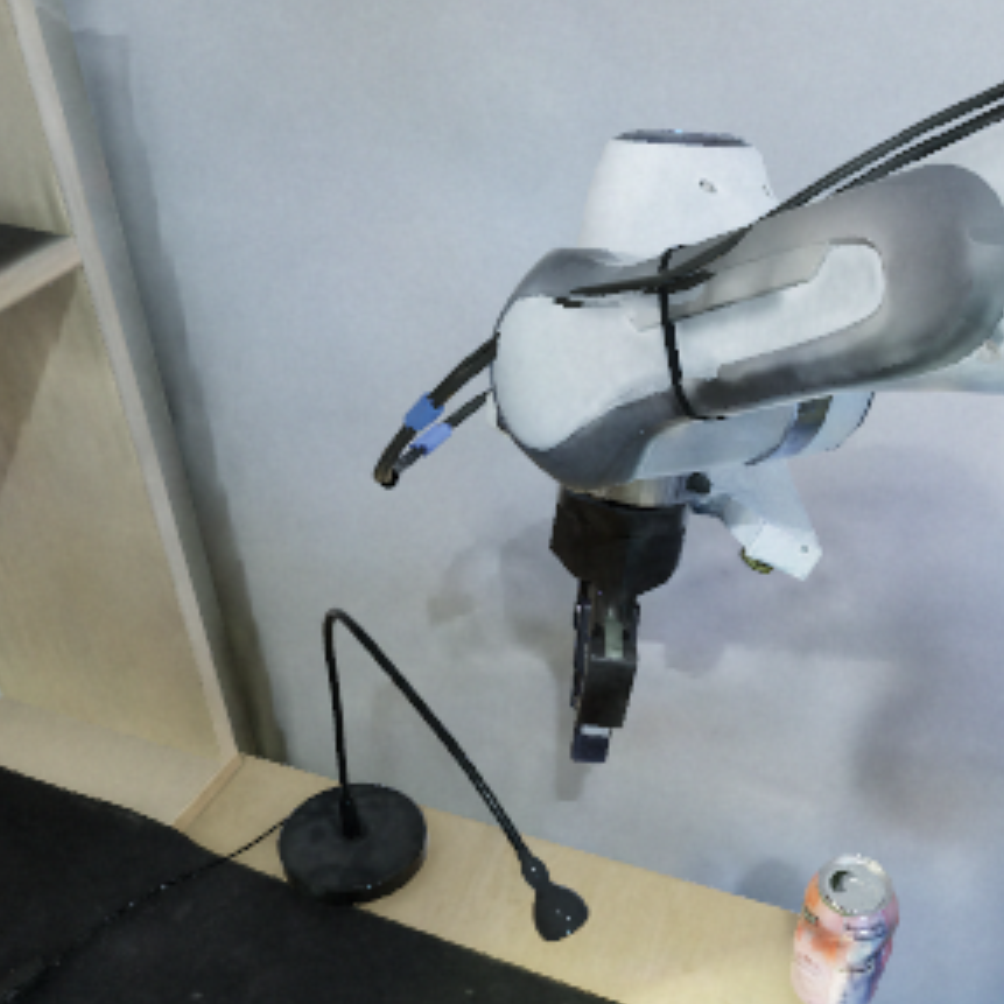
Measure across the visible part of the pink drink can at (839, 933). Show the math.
Real size: about 7.3 cm
Edges: (798, 923), (891, 946)
Size in the image = sqrt((891 - 798)^2 + (946 - 923)^2) = 96 px
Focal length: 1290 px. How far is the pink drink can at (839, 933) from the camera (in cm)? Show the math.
Distance = focal length * real size / size in the image = 1290 * 7.3 / 96 = 98.1 cm
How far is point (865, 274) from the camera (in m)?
0.408
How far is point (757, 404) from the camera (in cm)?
46.1
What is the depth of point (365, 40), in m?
1.059
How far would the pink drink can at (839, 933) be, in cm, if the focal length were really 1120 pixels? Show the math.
Distance = focal length * real size / size in the image = 1120 * 7.3 / 96 = 85.2 cm
